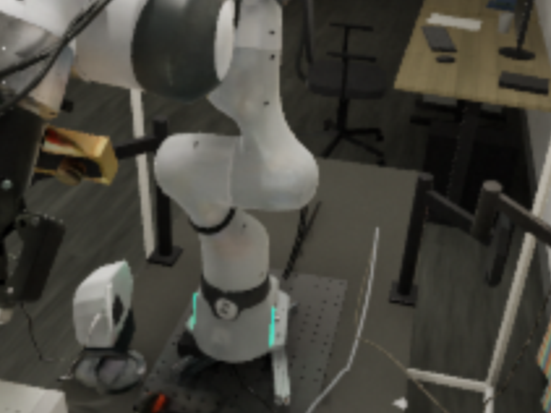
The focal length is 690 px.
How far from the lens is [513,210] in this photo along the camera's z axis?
1.076m

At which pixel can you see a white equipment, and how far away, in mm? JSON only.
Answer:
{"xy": [103, 338], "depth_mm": 1165}

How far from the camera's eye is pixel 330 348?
1.303m

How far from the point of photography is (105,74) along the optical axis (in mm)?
567

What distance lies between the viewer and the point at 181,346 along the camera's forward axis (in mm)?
1235

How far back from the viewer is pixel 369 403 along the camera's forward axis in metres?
1.199

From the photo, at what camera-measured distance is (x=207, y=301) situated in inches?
46.05
